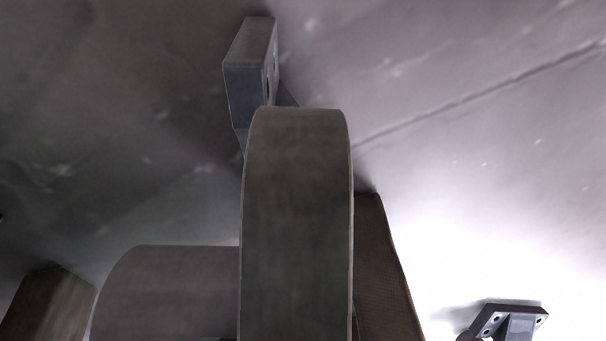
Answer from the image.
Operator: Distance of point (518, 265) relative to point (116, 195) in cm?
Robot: Around 50.4 cm.
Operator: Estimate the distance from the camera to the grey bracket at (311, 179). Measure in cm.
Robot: Around 5.3 cm.
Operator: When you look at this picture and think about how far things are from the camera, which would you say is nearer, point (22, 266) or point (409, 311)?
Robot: Point (409, 311).
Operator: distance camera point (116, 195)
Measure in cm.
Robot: Around 24.3 cm.
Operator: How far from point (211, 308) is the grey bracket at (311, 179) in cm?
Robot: Around 6.9 cm.
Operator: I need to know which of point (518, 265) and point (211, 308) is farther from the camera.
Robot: Point (518, 265).
